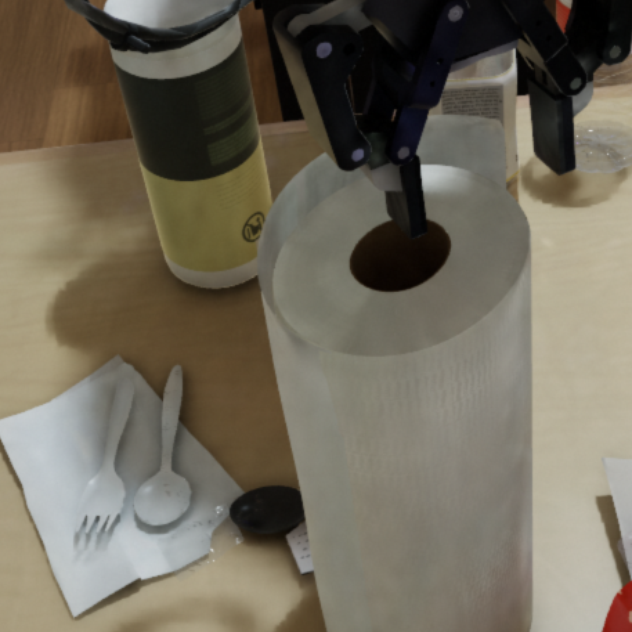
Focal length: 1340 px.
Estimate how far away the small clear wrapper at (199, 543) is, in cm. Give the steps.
Real span ≈ 4.5 cm
Edges: (167, 561), (234, 524)
Span in the image = √((234 - 167)² + (561 - 524)²) = 77 px
Distance = focal length · real span / span in the image = 1340 · 4.5 / 77 = 78.3 cm
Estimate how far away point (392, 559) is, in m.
0.61
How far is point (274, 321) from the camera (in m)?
0.55
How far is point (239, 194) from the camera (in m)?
0.90
